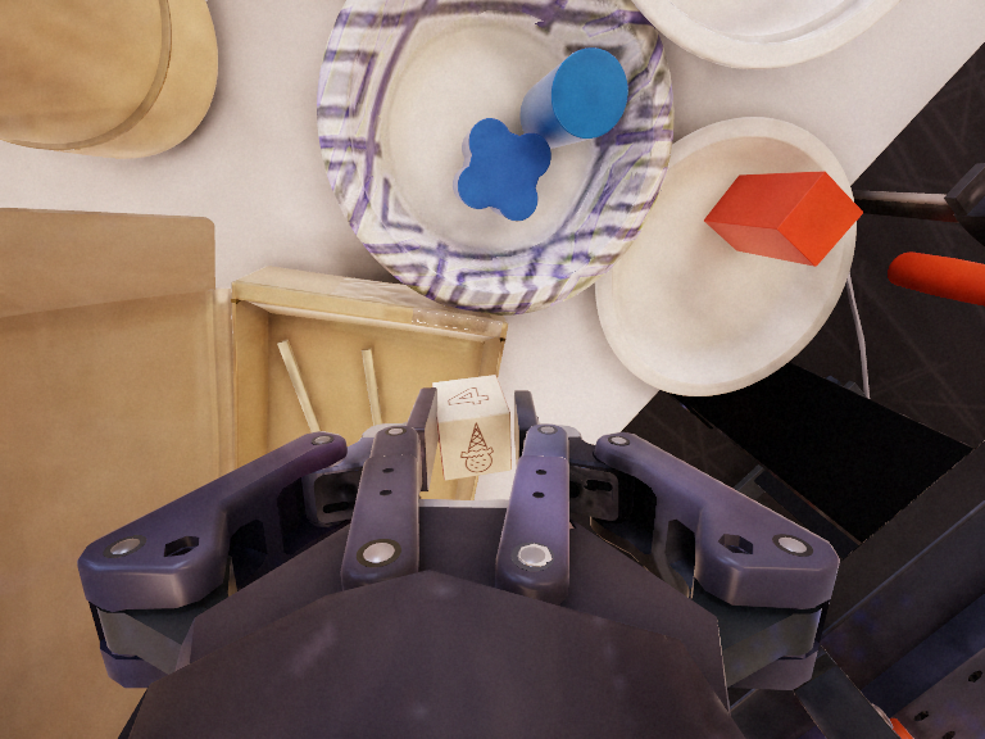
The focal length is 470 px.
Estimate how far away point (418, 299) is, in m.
0.226
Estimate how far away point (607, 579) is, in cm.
8.1
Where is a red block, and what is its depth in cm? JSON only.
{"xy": [791, 212], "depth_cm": 20.3}
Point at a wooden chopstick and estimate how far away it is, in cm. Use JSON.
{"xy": [284, 345], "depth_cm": 24.8}
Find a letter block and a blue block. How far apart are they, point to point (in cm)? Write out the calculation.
Letter block: at (463, 443), depth ≈ 17.5 cm
Blue block: at (591, 85), depth ≈ 17.2 cm
Offset across the image ≈ 14.0 cm
Depth offset = 17.5 - 17.2 = 0.3 cm
Total distance = √(offset across the image² + depth offset²) = √(14.0² + 0.3²) = 14.0 cm
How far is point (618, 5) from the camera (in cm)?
18.4
